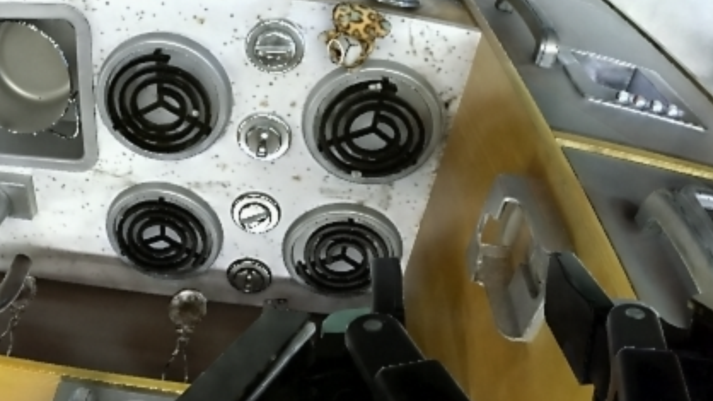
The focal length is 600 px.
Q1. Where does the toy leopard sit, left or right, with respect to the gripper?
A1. Left.

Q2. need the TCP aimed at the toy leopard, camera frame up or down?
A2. Up.

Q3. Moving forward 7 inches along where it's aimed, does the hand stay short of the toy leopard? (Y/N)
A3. Y.

